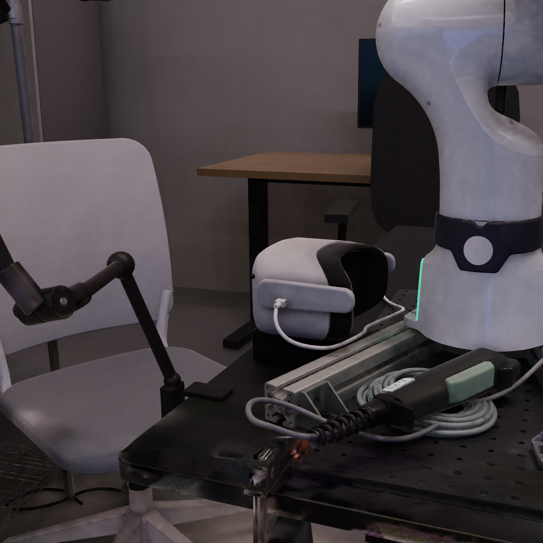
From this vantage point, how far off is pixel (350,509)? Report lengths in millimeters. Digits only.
620
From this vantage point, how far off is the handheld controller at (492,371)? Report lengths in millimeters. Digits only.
763
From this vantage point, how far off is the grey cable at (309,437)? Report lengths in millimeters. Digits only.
647
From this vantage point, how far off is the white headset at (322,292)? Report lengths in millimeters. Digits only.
824
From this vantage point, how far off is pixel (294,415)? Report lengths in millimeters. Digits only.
747
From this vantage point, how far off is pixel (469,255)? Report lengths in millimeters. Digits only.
818
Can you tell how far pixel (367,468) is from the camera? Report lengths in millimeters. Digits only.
671
